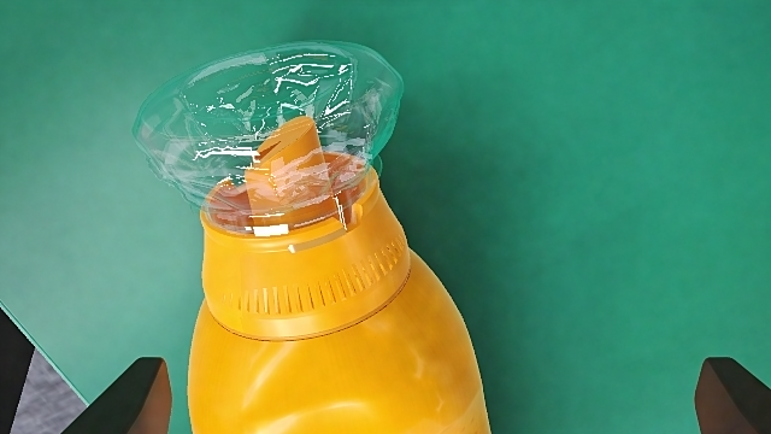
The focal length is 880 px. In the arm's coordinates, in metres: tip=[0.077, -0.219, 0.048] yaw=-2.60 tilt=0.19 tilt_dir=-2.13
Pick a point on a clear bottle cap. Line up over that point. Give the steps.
Clear bottle cap: at (247, 164)
Going straight down, the gripper lands at: (362, 177)
Offset right in the image: about -0.026 m
Offset up in the image: about 0.012 m
Image right, in the arm's axes = (cos(yaw), sin(yaw)) = (cos(-2.60), sin(-2.60)) = (-0.857, -0.516)
Image up, in the arm's axes = (-sin(yaw), cos(yaw)) = (0.516, -0.857)
Move = offset right * image right + offset up * image up = -0.026 * (-0.857, -0.516) + 0.012 * (0.516, -0.857) = (0.028, 0.003) m
Goal = tip + move = (0.077, -0.219) + (0.028, 0.003) = (0.105, -0.216) m
Distance to move = sqrt(0.028^2 + 0.003^2) = 0.028 m
Lined up before moving (within 0.02 m)? 0.028 >= 0.02, so no
